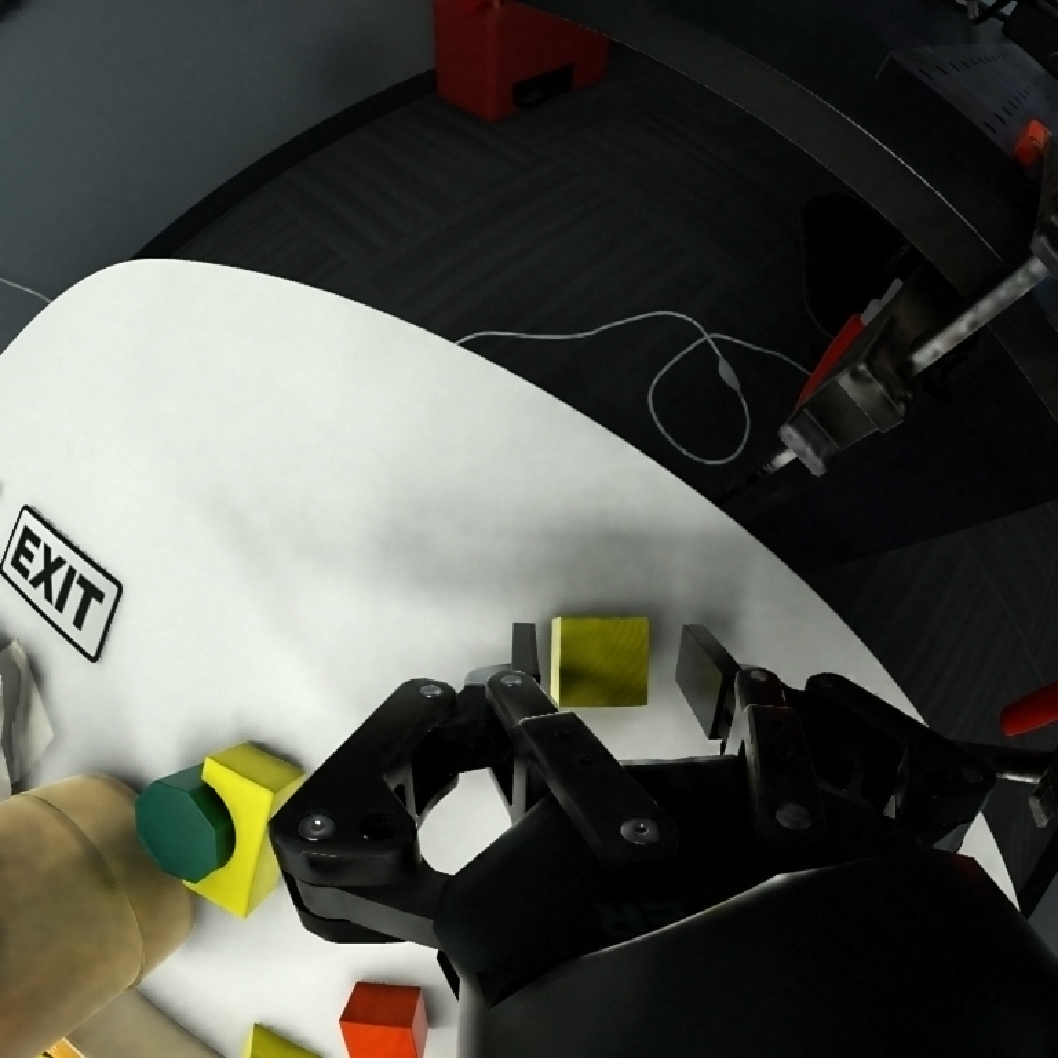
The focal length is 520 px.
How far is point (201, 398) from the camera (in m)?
0.20
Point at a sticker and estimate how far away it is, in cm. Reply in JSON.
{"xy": [32, 559], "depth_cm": 18.0}
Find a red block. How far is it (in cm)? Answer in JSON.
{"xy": [396, 1032], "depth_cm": 12.5}
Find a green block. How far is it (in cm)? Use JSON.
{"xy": [197, 839], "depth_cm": 12.9}
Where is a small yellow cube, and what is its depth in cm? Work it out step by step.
Pixel: (619, 663)
Endpoints: (599, 617), (599, 706)
Size in the image = 706 − 617 = 89 px
True size ≈ 2.9 cm
Depth = focal length × true size / size in the image = 520 × 2.9 / 89 = 16.9 cm
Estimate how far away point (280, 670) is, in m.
0.18
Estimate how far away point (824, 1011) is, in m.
0.02
